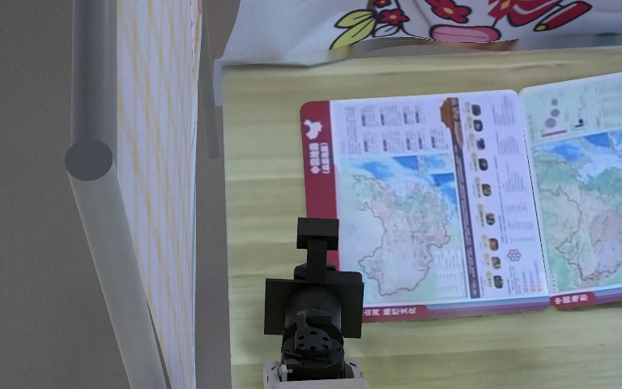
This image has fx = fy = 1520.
The z-distance from the camera to the point at (328, 377) is 145 centimetres.
The depth at the point at (446, 152) is 174 centimetres.
From the point at (338, 49) to the point at (603, 98) it is 33 centimetres.
The point at (603, 98) has a depth from the camera of 176 centimetres.
